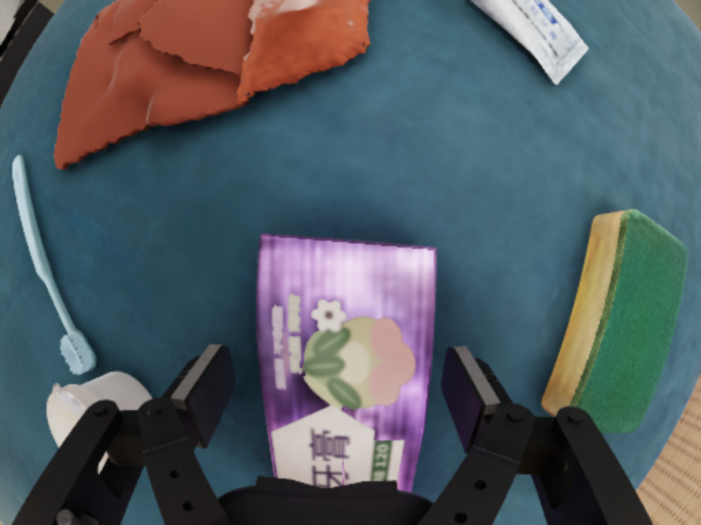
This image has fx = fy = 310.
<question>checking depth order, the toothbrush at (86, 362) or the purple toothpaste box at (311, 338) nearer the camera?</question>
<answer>The purple toothpaste box sits closer.</answer>
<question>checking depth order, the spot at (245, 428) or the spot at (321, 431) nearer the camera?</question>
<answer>The spot at (321, 431) sits closer.</answer>
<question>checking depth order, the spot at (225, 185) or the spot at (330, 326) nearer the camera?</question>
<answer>The spot at (330, 326) sits closer.</answer>
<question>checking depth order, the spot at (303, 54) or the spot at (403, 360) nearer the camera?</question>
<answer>The spot at (403, 360) sits closer.</answer>
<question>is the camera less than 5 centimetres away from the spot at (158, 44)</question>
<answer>No.</answer>
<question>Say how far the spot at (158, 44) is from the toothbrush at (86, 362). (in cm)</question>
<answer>Somewhere around 18.2 centimetres.</answer>
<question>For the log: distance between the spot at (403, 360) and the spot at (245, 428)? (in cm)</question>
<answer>Best guess: 9.8 centimetres.</answer>
